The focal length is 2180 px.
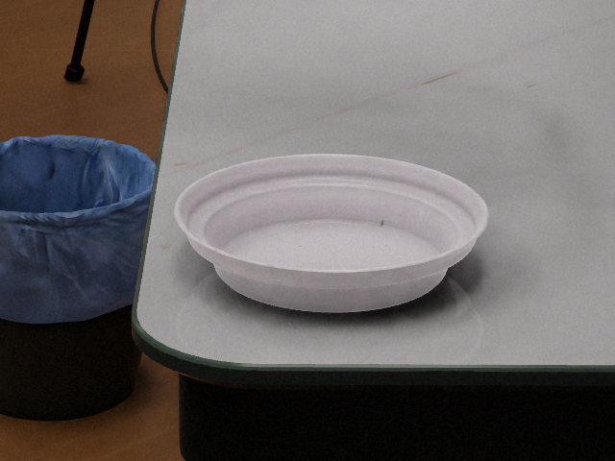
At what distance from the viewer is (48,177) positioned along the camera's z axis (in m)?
2.277

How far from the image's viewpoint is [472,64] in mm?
825

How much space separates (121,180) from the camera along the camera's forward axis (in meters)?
2.248

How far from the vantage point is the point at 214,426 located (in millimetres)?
613

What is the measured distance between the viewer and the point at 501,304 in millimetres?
621

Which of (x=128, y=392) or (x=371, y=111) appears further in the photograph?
(x=128, y=392)

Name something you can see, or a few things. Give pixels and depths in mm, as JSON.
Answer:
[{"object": "white round dish", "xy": [404, 214], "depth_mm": 667}]

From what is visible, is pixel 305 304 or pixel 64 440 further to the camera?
pixel 64 440

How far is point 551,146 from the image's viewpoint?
0.743 meters

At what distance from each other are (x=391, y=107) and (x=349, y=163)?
0.105m

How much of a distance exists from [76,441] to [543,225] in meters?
1.511

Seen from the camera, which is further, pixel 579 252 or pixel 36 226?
pixel 36 226

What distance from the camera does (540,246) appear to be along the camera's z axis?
661 mm

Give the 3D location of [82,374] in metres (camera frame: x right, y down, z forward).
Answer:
(-0.224, 0.143, 2.164)

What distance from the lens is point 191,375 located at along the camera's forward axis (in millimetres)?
589

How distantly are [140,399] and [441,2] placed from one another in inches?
54.09

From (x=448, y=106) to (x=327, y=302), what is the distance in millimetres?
188

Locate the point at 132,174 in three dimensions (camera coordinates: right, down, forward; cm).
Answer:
(-18.0, -5.8, 223.9)
